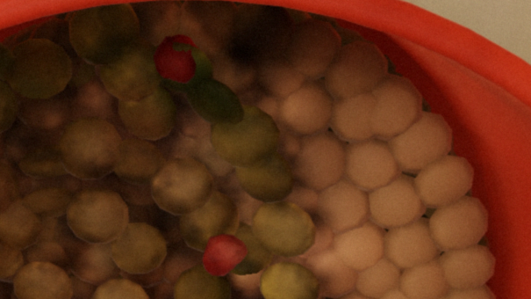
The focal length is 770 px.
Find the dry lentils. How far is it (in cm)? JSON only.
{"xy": [371, 165], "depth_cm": 7.3}
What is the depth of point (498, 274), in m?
0.08
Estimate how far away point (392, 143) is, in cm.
7.2
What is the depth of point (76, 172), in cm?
7.1
